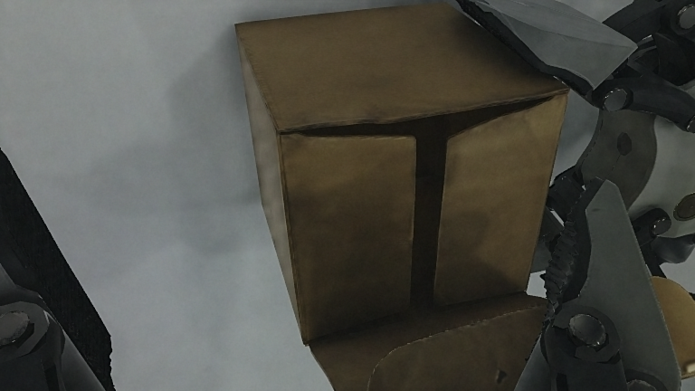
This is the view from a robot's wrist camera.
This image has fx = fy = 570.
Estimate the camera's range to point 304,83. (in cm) Roughly 15.8 centimetres.
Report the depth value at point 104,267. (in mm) Roughly 242 millimetres.
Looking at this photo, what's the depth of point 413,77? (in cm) Roughly 16.3 centimetres.
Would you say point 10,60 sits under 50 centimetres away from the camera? Yes.
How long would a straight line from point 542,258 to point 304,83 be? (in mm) Roughly 125 millimetres.
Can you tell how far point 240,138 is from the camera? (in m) Roughly 0.227 metres.
